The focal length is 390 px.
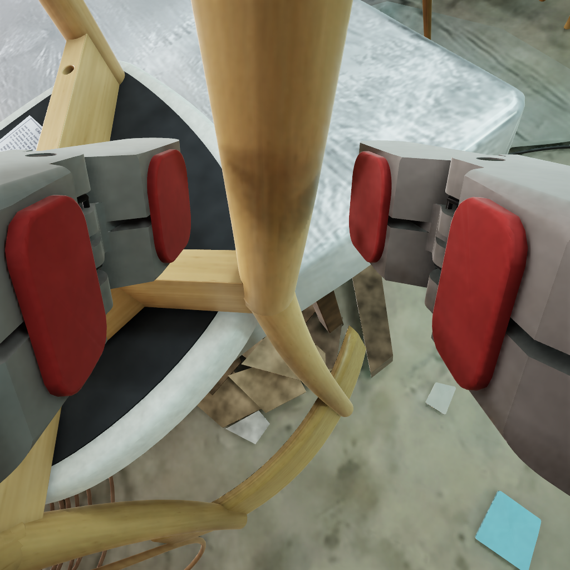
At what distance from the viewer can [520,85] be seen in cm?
133.0

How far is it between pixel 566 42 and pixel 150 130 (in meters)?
1.619

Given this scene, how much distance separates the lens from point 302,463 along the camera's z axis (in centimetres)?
57.6

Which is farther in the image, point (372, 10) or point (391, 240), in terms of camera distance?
point (372, 10)

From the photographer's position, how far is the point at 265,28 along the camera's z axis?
8.1 centimetres

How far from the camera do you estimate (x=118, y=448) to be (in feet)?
0.959

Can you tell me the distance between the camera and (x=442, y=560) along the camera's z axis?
84.7 cm

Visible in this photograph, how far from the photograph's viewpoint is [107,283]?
0.316 ft

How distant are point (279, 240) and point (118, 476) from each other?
1.160 meters

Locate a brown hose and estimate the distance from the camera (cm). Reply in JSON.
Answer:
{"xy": [119, 565], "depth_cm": 47.4}

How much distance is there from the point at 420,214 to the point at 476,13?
1.903 meters

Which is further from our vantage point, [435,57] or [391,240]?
[435,57]

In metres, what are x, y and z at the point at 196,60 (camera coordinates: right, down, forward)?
(-0.124, -0.316, 0.553)

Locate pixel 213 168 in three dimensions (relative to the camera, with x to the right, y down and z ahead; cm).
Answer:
(-6.9, -11.2, 38.0)

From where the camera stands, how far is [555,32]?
4.578ft

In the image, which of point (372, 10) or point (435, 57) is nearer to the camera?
point (435, 57)

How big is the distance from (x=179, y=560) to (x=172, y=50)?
3.602 feet

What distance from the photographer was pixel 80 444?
0.297 meters
